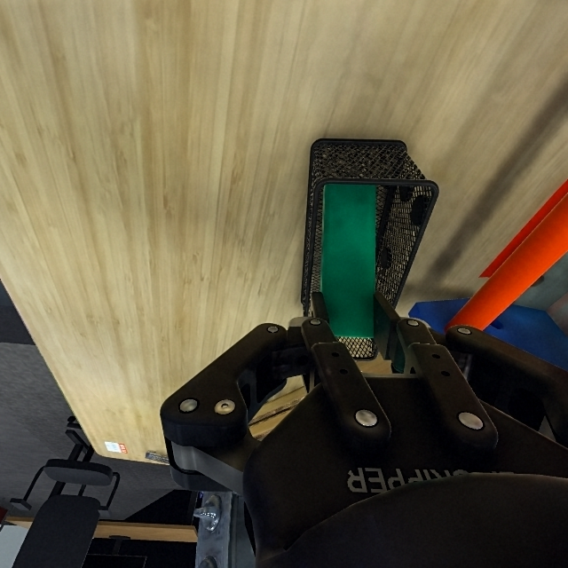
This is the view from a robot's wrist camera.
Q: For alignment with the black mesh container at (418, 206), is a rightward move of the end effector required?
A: yes
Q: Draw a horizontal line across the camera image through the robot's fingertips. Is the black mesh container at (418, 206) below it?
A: no
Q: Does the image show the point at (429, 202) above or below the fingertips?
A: above
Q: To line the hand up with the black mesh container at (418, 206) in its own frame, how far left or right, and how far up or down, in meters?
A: 0.036 meters right and 0.057 meters up
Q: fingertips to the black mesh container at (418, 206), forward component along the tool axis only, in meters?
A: 0.007 meters
